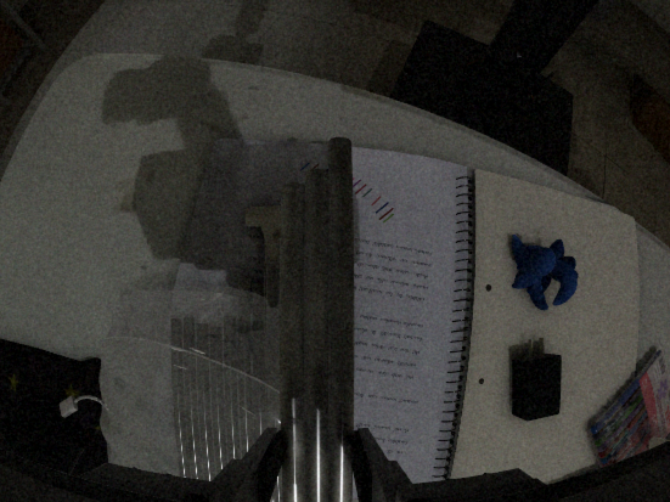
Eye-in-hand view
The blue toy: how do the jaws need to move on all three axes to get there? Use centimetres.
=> right 17.2 centimetres, up 9.4 centimetres, forward 10.8 centimetres
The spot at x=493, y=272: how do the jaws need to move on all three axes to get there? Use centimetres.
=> right 14.9 centimetres, up 9.2 centimetres, forward 13.9 centimetres
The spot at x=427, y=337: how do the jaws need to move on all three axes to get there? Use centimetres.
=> right 8.4 centimetres, up 3.8 centimetres, forward 13.0 centimetres
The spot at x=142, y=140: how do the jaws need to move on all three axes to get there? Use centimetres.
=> left 18.3 centimetres, up 23.1 centimetres, forward 14.2 centimetres
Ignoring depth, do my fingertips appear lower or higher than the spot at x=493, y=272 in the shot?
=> lower
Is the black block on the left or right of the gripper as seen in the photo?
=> right
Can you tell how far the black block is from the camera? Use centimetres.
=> 24.1 centimetres
